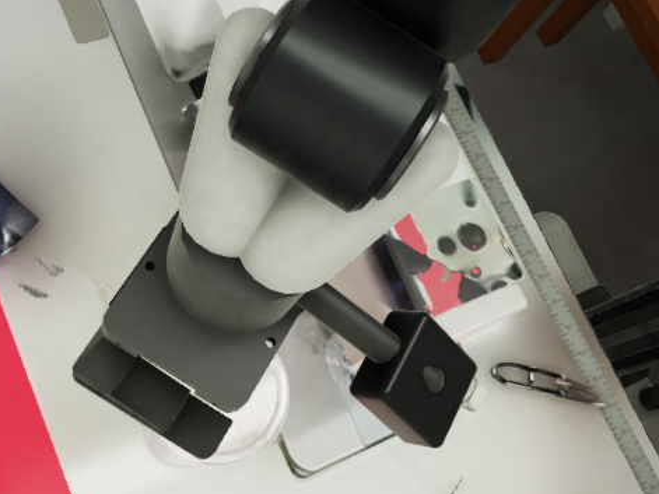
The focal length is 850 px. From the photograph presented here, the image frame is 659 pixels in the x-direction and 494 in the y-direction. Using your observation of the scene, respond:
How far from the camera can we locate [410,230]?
50.0 centimetres

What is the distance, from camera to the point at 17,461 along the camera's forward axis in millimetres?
609

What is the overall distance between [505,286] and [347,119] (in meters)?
0.295

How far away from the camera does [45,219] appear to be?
670 mm

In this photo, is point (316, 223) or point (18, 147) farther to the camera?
point (18, 147)

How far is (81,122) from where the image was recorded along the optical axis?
2.311 feet

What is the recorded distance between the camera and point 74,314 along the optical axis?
25.71 inches

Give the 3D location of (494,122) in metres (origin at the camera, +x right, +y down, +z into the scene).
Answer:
(0.338, -0.256, 1.748)

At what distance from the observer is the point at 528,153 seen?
5.731 ft

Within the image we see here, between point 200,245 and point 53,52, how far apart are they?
1.610 ft

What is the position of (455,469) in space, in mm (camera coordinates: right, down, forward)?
(103, 182, 701)

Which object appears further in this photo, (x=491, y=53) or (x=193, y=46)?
(x=491, y=53)

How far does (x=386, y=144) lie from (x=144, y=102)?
1.709 feet

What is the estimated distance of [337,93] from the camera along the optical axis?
0.794 feet

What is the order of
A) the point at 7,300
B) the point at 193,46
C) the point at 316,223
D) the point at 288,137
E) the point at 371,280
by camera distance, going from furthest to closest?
the point at 193,46 > the point at 7,300 > the point at 371,280 > the point at 316,223 > the point at 288,137

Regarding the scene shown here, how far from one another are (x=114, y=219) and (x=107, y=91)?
116mm

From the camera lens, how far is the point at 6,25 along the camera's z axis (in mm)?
713
